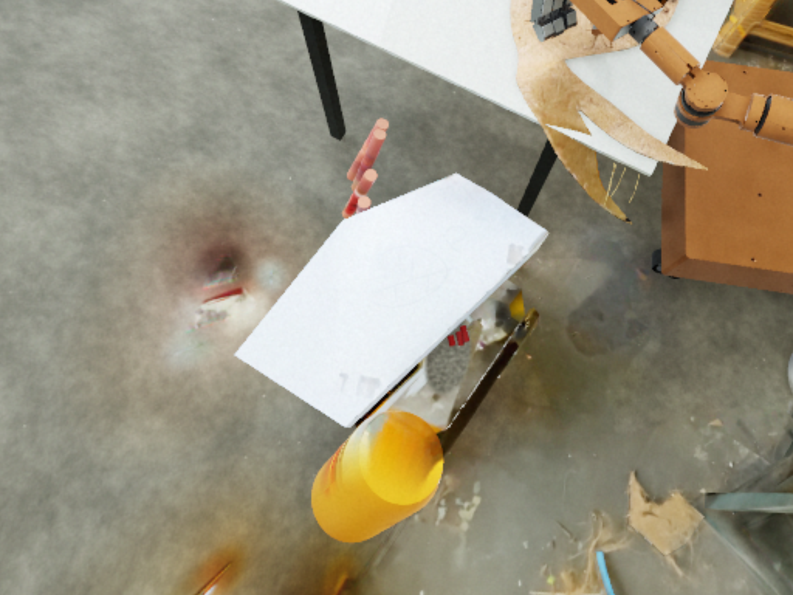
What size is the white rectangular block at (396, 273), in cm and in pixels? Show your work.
Physical size ~ 52.7 cm
Edge pixels: (280, 384), (486, 189)
Apparent size = sqrt((486 - 280)**2 + (384 - 189)**2) = 284 px
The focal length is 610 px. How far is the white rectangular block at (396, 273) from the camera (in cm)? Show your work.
Distance from the camera = focal length * physical size / apparent size = 610 * 52.7 / 284 = 113.2 cm
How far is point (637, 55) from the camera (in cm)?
121.1
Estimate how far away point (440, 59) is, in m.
1.188
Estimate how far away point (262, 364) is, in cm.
107.1
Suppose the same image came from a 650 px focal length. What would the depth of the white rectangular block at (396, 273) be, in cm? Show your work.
Distance from the camera = focal length * physical size / apparent size = 650 * 52.7 / 284 = 120.6 cm
